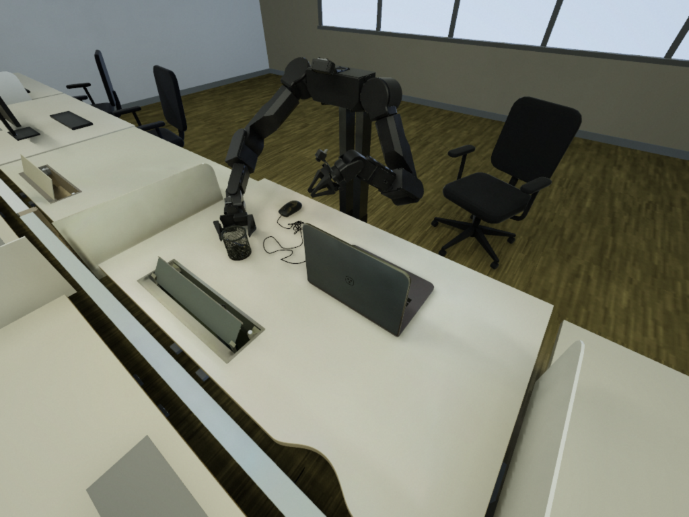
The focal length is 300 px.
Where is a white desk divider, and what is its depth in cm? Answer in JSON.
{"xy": [159, 200], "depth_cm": 118.4}
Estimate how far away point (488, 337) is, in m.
0.868
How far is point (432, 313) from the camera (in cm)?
93.1
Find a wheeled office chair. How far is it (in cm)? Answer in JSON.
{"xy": [486, 200], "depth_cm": 205.1}
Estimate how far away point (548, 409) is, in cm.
63.9
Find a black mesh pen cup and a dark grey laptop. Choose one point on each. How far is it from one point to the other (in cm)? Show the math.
Black mesh pen cup: at (236, 254), depth ≈ 112.7 cm
Dark grey laptop: at (330, 265), depth ≈ 87.4 cm
Difference across the image ≈ 36.3 cm
Depth difference = 112.7 - 87.4 = 25.3 cm
Distance = √(difference across the image² + depth difference²) = √(36.3² + 25.3²) = 44.2 cm
